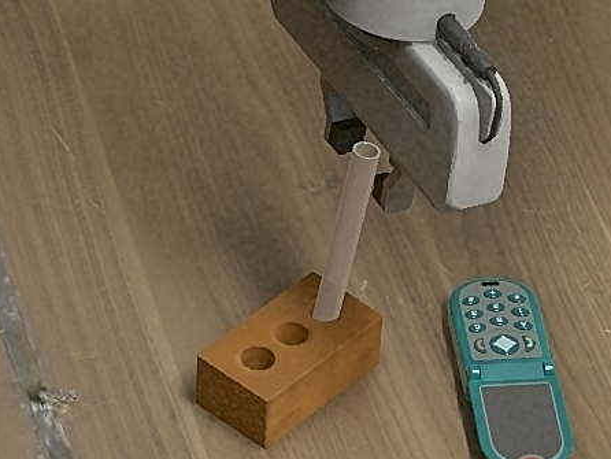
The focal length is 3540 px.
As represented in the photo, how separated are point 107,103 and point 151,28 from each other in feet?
0.265

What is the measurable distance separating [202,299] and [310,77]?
219mm

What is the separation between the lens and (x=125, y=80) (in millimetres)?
2219

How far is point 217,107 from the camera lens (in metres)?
2.203

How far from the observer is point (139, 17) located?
2267 millimetres

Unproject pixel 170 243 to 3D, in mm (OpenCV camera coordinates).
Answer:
(-80, 8, 2106)

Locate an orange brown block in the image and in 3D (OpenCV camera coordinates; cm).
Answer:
[234, 370], at (-3.9, 7.9, 196.9)

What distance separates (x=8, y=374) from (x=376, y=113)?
281 mm

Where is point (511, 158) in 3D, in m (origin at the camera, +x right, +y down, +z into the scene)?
(0.127, -0.044, 2.179)

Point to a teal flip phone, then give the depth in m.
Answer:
[530, 387], 1.999 m

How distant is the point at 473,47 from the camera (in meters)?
1.822

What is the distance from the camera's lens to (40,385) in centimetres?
200.9

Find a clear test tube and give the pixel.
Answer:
(325, 311)

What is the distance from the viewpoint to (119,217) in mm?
2121

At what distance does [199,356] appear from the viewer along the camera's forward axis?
6.486ft

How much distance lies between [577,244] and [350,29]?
30.8 centimetres

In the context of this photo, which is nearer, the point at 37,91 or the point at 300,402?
the point at 300,402

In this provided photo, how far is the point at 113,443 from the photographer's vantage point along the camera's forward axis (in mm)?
1977
